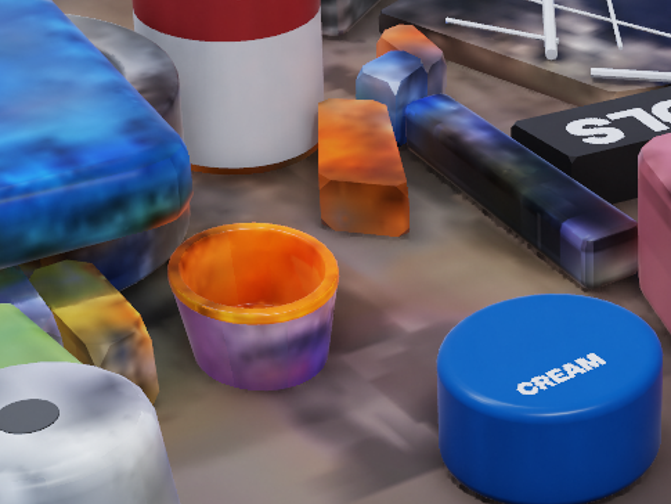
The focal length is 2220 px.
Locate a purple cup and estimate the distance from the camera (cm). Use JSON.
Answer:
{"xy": [213, 349], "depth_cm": 62.1}

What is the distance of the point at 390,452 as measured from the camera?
594mm

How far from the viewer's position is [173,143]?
23.78 inches

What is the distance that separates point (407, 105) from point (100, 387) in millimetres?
293

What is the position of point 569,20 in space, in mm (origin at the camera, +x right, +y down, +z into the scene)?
(87, -86, 819)

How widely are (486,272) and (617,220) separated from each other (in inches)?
1.74

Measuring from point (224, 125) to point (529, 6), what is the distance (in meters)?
0.156

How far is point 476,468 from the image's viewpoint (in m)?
0.567

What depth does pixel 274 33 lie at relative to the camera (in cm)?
72.1

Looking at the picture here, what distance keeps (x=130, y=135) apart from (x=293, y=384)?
0.274 feet

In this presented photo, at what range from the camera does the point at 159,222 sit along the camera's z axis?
0.603 meters

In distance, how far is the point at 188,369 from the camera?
0.637m

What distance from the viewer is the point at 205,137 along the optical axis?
738mm

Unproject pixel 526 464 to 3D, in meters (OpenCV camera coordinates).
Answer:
(0.048, 0.053, 0.558)

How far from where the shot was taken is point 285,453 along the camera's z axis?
59.6 cm

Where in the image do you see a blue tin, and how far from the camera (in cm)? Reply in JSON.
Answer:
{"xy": [549, 427], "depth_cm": 55.2}
